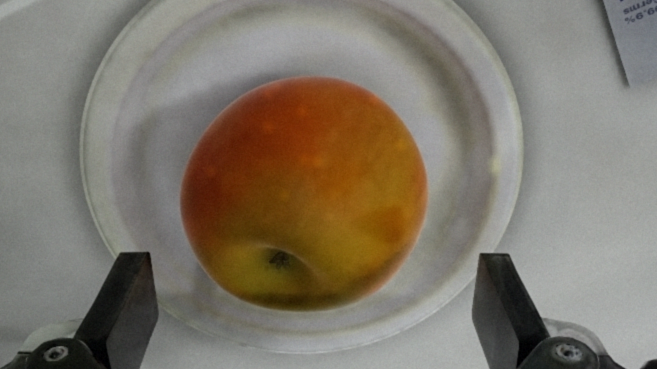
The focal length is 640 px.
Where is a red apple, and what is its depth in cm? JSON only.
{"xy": [313, 187], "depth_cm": 16.6}
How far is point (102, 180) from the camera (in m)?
0.22
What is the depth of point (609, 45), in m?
0.21
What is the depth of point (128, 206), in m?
0.23
